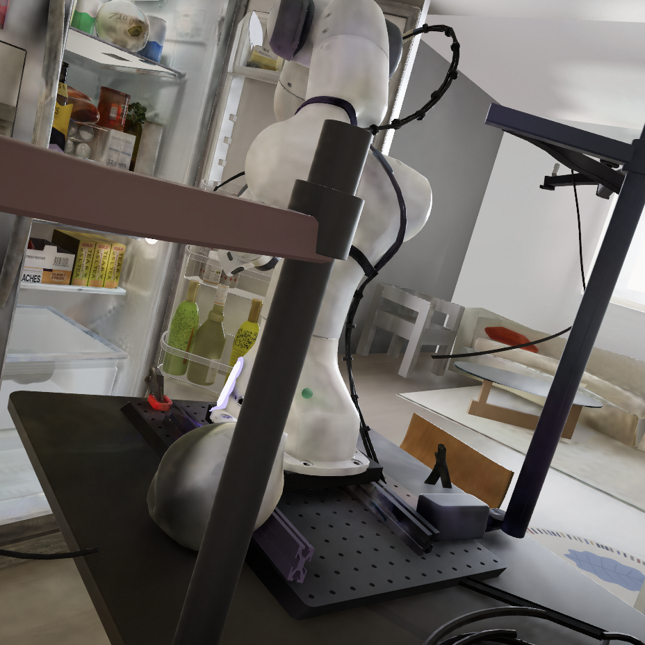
Question: Between the power brick @ (448,517) and the round whitish packaged food @ (129,30), which is nearer the lens?
Answer: the power brick

Question: Camera-to-green bottle @ (183,326) range? [mm]
Answer: about 1670 mm

Question: What distance separates the surface at (44,445) from the camera? [mm]
Answer: about 721 mm

Question: What distance separates the surface at (76,181) from the camera? [mm]
Answer: about 254 mm

